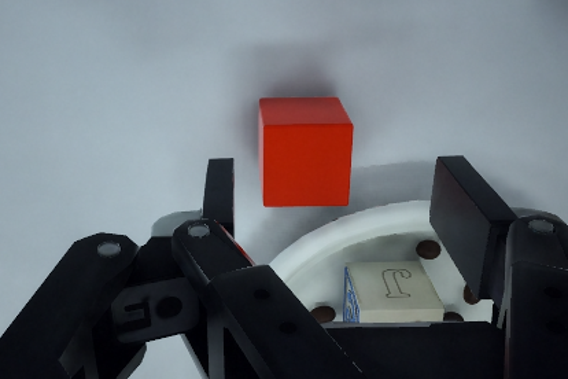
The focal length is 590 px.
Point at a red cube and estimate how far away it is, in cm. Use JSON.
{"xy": [303, 127], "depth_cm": 18.8}
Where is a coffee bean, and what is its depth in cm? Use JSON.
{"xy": [430, 247], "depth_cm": 23.0}
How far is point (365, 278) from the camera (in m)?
0.23
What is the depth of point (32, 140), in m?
0.23
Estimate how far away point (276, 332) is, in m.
0.09
